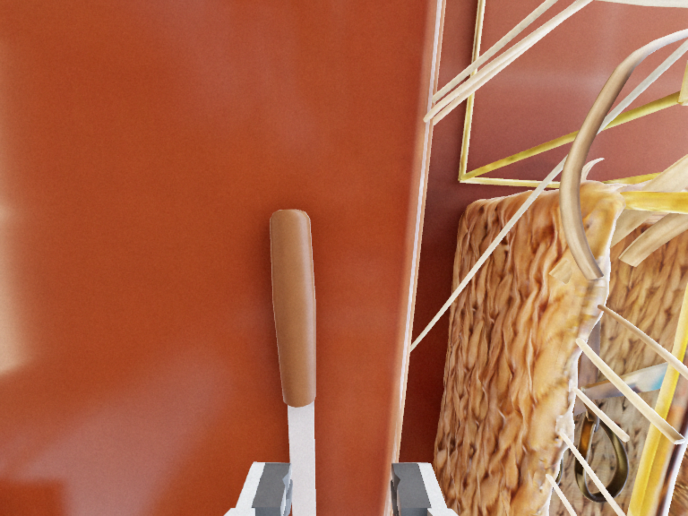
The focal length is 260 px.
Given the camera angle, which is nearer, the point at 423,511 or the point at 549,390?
the point at 423,511

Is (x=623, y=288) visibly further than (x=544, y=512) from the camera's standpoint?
Yes

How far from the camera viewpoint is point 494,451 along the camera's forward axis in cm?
17.8

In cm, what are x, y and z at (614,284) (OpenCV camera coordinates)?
(25.9, 2.5, 24.4)

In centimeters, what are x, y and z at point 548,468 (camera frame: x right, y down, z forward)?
(11.0, 11.3, 13.7)

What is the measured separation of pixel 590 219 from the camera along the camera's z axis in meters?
0.12

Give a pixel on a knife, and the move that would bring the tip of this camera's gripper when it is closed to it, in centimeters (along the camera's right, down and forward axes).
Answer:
[295, 383], offset (-2.0, -3.0, 1.0)

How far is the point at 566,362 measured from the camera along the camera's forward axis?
123 millimetres

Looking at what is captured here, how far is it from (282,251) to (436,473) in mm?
310

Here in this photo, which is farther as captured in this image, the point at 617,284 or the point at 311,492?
the point at 617,284

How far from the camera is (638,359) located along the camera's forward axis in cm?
25.7

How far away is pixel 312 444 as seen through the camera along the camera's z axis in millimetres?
120

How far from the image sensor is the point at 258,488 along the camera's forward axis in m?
0.09

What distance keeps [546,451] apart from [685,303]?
101 mm

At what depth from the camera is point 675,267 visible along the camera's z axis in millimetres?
241

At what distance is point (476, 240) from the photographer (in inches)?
8.28

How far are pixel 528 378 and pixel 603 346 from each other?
0.19 metres

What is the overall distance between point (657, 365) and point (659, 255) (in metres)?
0.11
